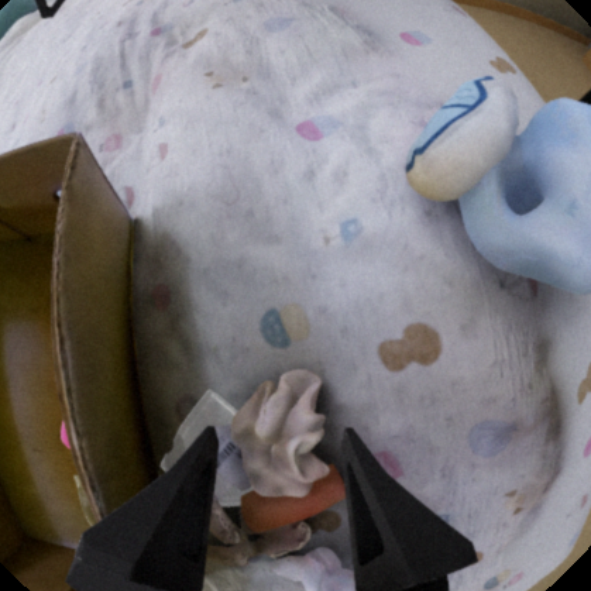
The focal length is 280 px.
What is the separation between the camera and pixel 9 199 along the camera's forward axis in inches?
3.38

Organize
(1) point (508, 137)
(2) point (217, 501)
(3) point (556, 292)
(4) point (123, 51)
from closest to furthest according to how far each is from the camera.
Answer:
(1) point (508, 137) → (3) point (556, 292) → (2) point (217, 501) → (4) point (123, 51)

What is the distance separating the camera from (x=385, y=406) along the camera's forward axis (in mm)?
123

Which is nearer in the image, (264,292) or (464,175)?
(464,175)

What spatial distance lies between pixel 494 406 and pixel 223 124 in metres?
0.202

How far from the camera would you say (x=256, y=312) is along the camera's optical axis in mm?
136

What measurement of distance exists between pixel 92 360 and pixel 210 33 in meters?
0.239

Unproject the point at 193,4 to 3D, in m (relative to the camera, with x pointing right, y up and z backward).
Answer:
(-0.101, 0.295, -0.151)

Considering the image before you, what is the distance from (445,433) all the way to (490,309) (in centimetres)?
6.4

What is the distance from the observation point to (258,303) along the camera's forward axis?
13.6 cm

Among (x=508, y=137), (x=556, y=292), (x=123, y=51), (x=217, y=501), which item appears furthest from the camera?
(x=123, y=51)

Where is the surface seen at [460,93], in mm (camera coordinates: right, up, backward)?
(61, 72, -68)

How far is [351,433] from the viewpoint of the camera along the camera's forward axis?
0.339 feet

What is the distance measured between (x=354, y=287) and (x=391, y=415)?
67mm

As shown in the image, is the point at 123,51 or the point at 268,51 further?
the point at 123,51

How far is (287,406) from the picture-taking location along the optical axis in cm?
11.0

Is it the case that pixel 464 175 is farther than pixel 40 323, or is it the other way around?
pixel 40 323

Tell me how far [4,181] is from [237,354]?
0.514ft

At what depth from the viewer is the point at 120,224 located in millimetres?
135

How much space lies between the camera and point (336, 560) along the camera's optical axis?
110 mm

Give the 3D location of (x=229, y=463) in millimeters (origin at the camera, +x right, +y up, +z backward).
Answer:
(-34, -89, -124)

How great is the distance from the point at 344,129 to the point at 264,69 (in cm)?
7.9

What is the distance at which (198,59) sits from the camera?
0.138 metres
